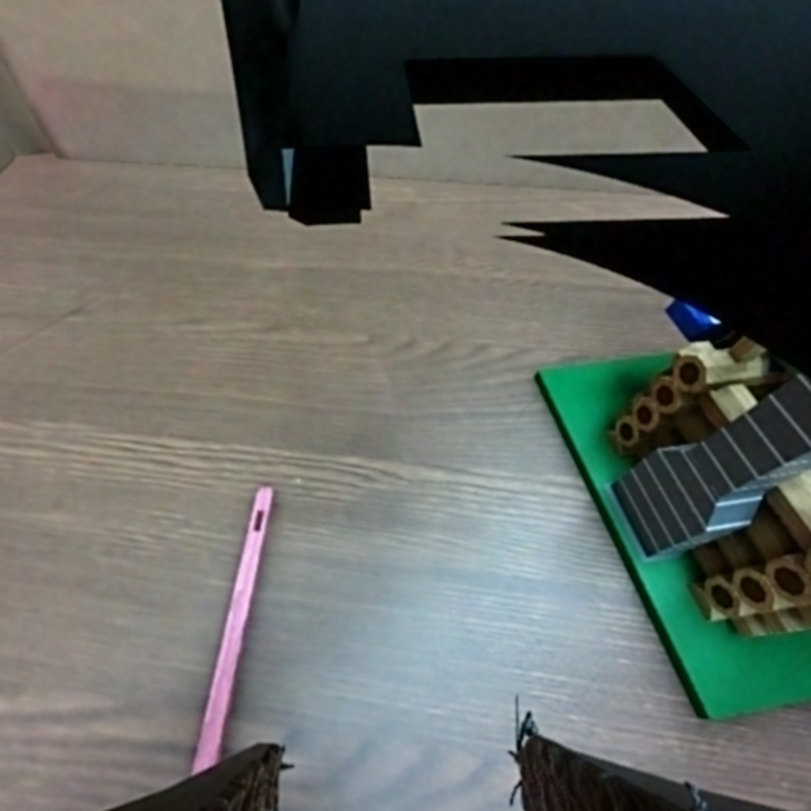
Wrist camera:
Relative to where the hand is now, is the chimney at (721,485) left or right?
Right, I think.

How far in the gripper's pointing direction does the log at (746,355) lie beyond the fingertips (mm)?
Approximately 117 mm.

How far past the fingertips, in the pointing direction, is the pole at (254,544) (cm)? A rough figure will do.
18 cm ahead.

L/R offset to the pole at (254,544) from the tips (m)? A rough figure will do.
Just about 0.07 m to the left.

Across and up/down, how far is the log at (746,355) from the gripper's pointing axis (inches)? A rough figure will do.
Shift 7 in to the right and 5 in up.

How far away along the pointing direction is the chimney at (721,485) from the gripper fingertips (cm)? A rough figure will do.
11 cm along the approach axis.

